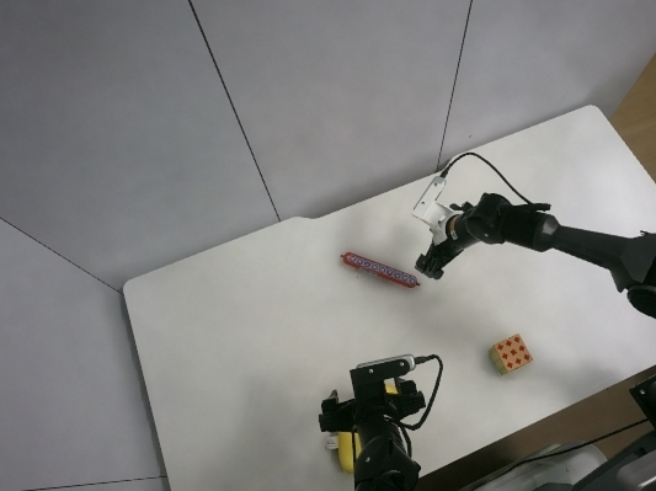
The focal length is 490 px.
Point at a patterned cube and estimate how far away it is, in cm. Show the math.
Position in the image: (510, 352)
Endpoints: (494, 362), (525, 346)
Span in the image = sqrt((525 - 494)**2 + (362 - 346)**2) = 35 px
True span ~ 7.0 cm
Distance from the camera = focal length * true span / span in the image = 490 * 7.0 / 35 = 98.0 cm
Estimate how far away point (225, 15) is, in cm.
61.3
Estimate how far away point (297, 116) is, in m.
0.833
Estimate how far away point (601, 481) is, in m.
0.885
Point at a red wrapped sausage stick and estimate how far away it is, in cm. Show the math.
Position in the image: (394, 275)
Endpoints: (341, 255), (419, 284)
Span in the image = sqrt((419 - 341)**2 + (284 - 255)**2) = 83 px
True span ~ 17.9 cm
Distance from the camera = focal length * true span / span in the image = 490 * 17.9 / 83 = 105.7 cm
